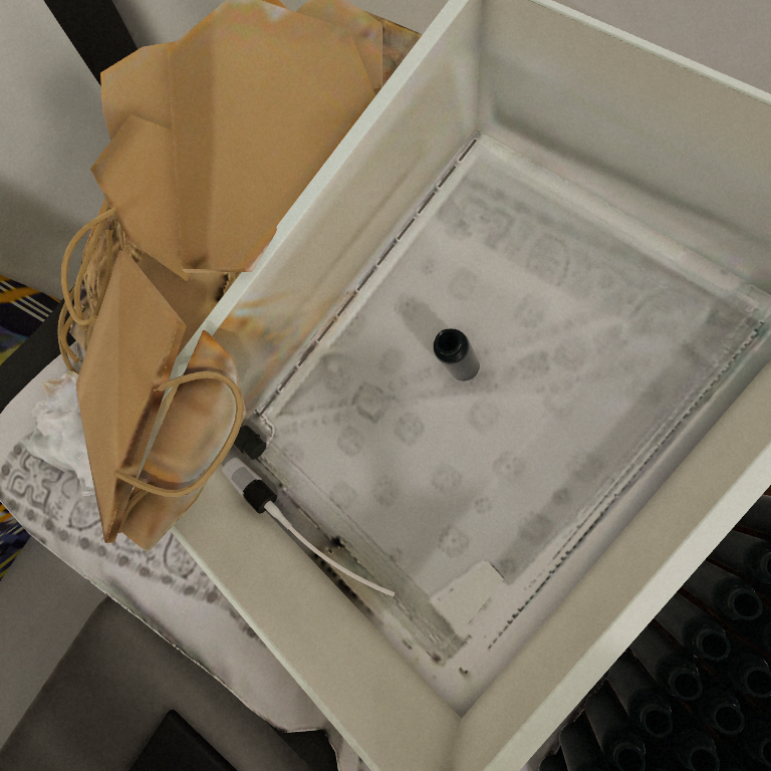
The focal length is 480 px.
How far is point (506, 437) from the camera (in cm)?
28.1
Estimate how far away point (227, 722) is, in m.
0.46
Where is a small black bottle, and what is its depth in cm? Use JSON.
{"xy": [706, 587], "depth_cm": 22.6}
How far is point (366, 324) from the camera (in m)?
0.32
